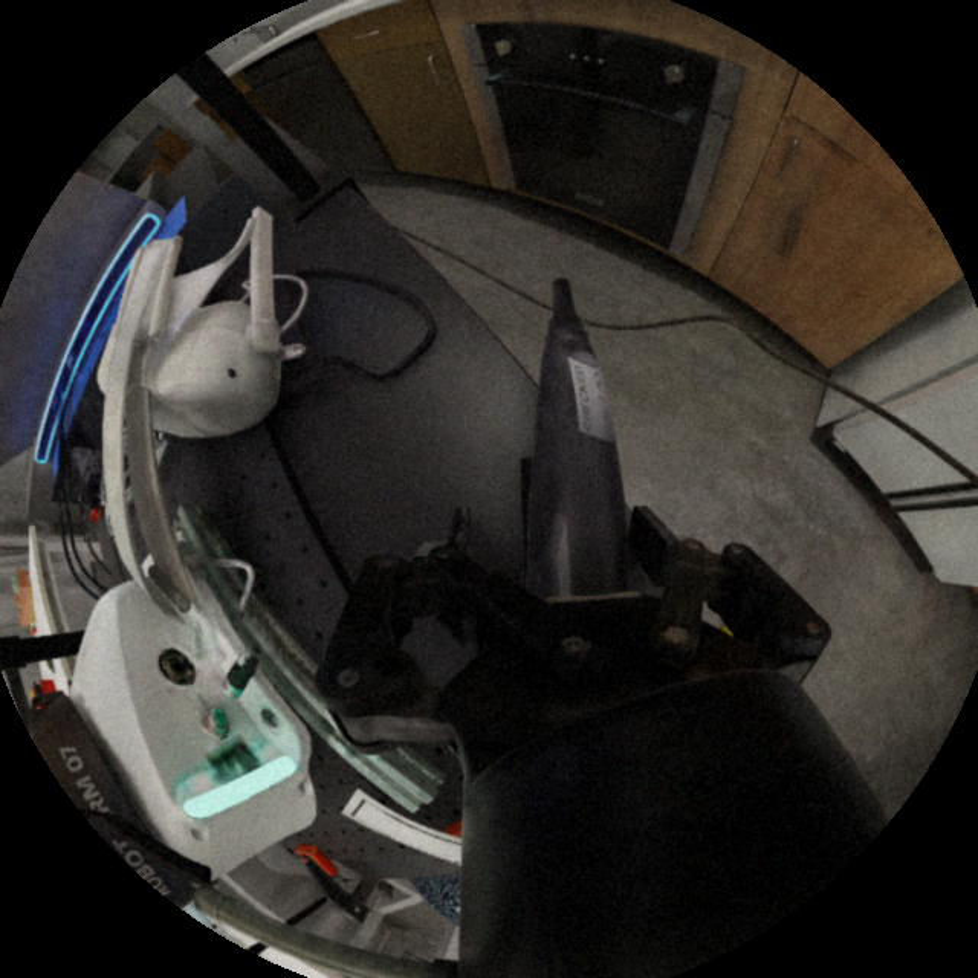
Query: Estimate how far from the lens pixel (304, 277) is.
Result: 24.1cm
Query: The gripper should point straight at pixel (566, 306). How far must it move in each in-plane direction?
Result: 1.2cm to the right and 10.4cm up
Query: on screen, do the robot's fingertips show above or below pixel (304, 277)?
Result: below
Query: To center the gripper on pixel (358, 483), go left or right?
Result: left
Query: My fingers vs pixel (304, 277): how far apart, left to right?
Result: 18.4cm to the left
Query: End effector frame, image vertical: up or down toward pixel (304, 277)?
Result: up
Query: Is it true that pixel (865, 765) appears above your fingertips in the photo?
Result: no
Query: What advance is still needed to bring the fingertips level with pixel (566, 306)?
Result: 3.9cm
